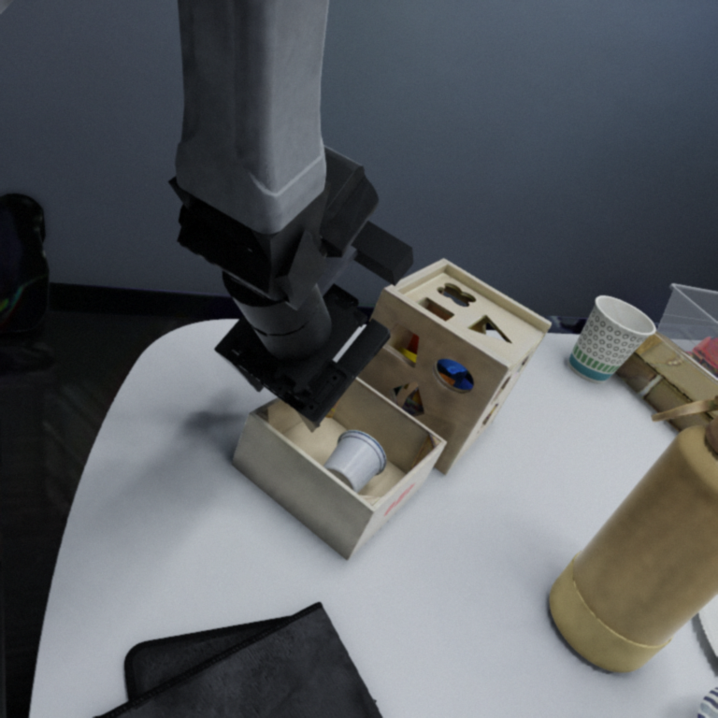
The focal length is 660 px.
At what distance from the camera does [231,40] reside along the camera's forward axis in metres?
0.26

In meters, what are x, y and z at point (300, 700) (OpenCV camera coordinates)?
(-0.036, 0.212, 0.411)

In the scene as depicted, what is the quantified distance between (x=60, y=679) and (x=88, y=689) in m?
0.02

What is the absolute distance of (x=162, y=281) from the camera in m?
1.90

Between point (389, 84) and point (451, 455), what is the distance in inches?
55.62

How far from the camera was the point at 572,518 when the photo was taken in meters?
0.68

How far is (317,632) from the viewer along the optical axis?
17.80 inches

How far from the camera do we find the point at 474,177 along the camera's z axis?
2.11m

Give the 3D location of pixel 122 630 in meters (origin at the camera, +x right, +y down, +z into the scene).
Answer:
(-0.153, 0.175, 0.426)

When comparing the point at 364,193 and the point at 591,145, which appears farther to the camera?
the point at 591,145

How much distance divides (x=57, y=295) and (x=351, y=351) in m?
1.50

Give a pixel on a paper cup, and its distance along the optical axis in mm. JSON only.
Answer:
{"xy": [594, 351], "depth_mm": 903}

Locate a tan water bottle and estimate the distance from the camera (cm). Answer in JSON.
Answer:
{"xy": [614, 611], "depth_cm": 50.5}

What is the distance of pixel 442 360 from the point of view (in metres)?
0.69

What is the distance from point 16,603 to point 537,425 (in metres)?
0.96

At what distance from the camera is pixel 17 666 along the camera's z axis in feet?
3.54

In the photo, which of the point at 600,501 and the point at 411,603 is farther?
the point at 600,501

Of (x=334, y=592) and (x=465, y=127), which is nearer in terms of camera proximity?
(x=334, y=592)

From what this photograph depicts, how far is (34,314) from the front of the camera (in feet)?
5.30
